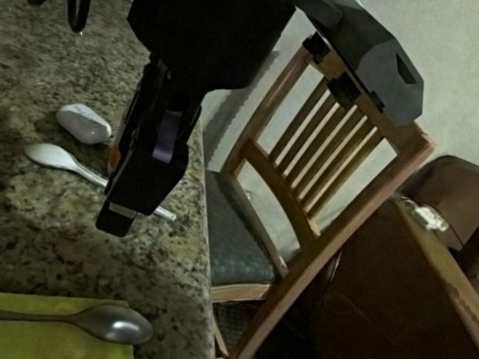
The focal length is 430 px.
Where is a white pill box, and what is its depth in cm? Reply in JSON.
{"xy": [83, 125], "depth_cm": 47.6}
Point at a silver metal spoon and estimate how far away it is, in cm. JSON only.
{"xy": [127, 319], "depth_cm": 30.3}
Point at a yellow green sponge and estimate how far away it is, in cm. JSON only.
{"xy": [15, 357], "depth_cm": 26.5}
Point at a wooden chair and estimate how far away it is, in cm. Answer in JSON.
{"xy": [238, 253], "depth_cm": 99.6}
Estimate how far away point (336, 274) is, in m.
1.582
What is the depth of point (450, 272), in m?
1.217
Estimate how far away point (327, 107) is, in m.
1.042
